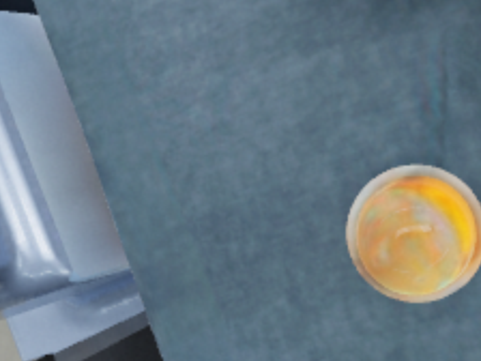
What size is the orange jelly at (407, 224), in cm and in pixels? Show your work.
True size ≈ 9.0 cm
Edge pixels: (367, 184), (465, 283)
Size in pixels = √((465 - 367)² + (283 - 184)²) = 139 px
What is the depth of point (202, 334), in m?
0.41
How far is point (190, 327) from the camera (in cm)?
41.0
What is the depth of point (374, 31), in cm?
36.6
